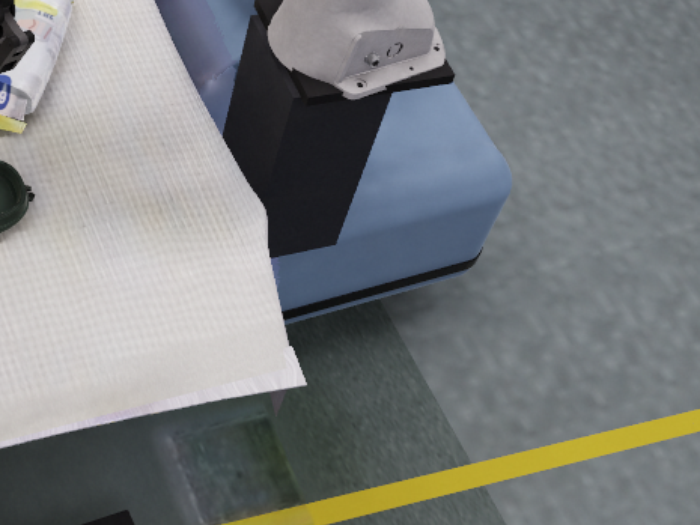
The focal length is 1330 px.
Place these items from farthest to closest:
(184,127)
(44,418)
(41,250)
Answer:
(184,127) → (41,250) → (44,418)

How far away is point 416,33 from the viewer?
1.61 meters

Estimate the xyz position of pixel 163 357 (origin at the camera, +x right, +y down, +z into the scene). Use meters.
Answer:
(-0.186, 0.095, 1.328)

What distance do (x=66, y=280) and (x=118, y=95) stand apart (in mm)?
264

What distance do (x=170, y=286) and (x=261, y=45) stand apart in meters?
0.40

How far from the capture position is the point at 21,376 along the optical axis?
1.28 meters

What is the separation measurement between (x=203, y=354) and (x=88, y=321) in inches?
4.69

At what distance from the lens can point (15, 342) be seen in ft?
4.27

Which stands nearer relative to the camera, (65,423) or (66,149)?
(65,423)

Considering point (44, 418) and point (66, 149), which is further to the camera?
point (66, 149)

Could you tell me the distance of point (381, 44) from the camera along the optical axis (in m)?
1.58

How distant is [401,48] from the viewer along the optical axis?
1618 millimetres

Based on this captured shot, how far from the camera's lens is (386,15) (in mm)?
1557

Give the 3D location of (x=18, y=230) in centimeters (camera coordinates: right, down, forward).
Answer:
(-34.0, -3.2, 138.0)

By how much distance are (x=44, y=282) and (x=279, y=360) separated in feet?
0.81

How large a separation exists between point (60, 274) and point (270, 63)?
0.42m

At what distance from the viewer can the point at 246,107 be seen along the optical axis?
1.73 meters

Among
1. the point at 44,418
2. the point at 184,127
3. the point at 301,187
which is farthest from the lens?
the point at 301,187

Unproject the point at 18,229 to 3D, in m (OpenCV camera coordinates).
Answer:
(-0.340, -0.034, 1.381)

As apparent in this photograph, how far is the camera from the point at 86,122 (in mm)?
1485

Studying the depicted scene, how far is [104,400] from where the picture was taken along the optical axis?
128.4 centimetres

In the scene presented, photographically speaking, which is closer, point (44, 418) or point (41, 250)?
point (44, 418)

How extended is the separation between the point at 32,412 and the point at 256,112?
581 mm
